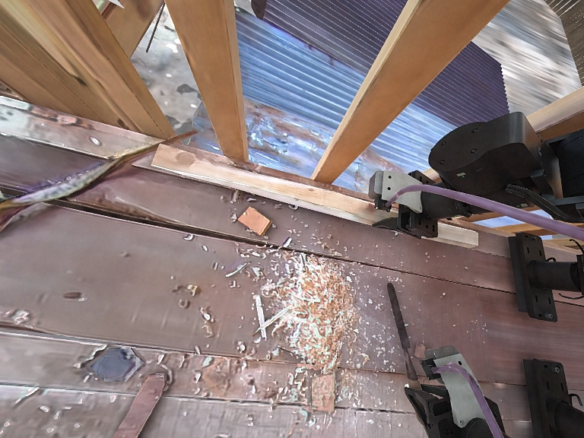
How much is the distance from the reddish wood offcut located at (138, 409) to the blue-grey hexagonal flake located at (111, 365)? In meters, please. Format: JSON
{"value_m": 0.077}

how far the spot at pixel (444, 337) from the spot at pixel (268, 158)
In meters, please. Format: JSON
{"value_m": 0.864}

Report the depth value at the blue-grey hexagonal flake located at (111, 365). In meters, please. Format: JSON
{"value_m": 0.276}

